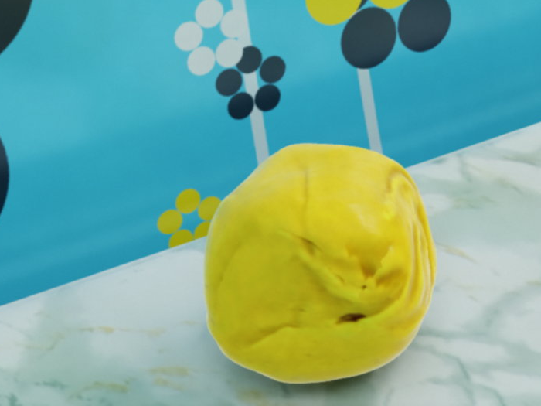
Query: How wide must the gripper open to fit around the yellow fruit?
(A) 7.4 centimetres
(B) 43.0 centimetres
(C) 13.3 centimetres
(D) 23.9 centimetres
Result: A
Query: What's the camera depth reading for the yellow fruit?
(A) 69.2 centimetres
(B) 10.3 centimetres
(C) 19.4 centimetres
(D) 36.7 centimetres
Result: D
